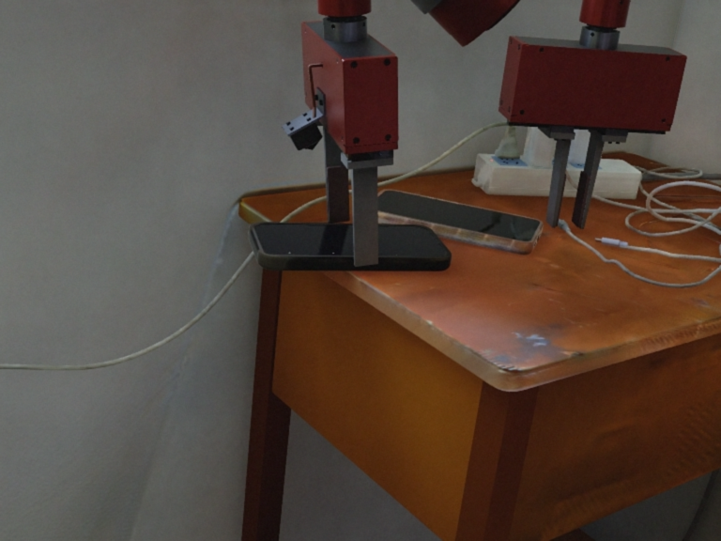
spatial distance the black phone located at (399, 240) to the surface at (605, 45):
26.7 cm
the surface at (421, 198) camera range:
104.2 cm
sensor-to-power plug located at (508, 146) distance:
113.2 cm
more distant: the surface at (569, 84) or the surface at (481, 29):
The surface at (569, 84)
